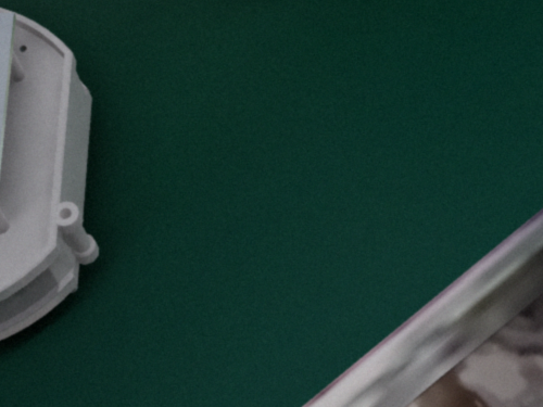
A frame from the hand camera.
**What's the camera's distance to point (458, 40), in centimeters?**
~32.3 centimeters.

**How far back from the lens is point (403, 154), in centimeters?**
~31.1 centimeters.

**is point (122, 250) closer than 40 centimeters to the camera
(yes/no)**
Yes.

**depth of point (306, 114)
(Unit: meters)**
~0.318 meters.

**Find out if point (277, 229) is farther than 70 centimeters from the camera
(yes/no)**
No.

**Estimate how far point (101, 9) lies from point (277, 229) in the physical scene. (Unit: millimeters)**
~71 millimeters.

